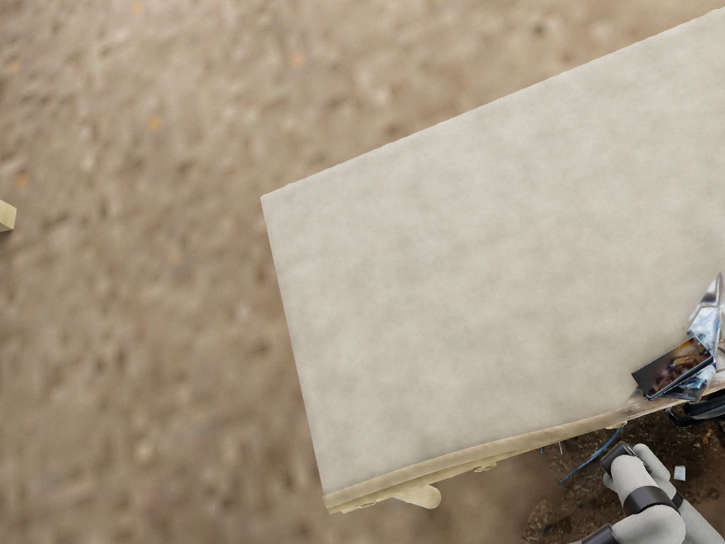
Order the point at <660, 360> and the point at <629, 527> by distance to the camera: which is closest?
the point at <629, 527>
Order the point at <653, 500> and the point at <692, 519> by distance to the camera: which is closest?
the point at <653, 500>
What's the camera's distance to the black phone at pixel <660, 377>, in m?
1.78 meters
